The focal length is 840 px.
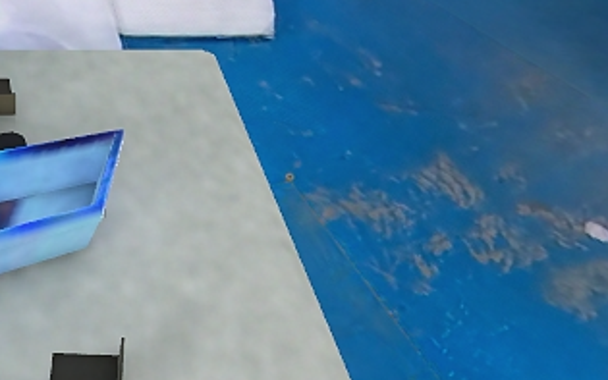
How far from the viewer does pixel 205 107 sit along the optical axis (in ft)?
4.10

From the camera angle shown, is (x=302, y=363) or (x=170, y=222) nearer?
(x=302, y=363)

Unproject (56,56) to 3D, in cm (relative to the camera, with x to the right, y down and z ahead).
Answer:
(-34.2, -18.4, 124.2)

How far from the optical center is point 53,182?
1.06m

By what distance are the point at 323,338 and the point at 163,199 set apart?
27.8 cm

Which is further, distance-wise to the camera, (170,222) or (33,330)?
(170,222)

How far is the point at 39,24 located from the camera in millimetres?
2402

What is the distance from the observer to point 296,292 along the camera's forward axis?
106.2cm

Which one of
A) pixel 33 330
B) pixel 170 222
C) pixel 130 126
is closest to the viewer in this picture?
pixel 33 330

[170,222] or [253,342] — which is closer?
[253,342]

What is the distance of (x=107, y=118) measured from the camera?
118.5 centimetres

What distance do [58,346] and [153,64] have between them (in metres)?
0.50

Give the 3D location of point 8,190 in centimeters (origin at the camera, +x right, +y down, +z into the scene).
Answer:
(-34.4, 0.2, 103.8)

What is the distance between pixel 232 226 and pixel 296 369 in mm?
222

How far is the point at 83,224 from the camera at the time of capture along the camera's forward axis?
3.242ft

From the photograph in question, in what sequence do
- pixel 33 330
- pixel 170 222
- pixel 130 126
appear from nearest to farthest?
1. pixel 33 330
2. pixel 170 222
3. pixel 130 126

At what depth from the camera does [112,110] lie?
47.15 inches

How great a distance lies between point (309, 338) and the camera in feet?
3.34

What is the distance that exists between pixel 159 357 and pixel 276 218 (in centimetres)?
27.2

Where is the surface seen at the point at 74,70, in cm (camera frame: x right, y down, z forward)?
(-31.7, -16.4, 123.2)

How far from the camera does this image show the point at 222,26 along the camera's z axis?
2.67 m

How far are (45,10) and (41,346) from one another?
5.484 ft

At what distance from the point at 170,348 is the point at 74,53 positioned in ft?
1.65
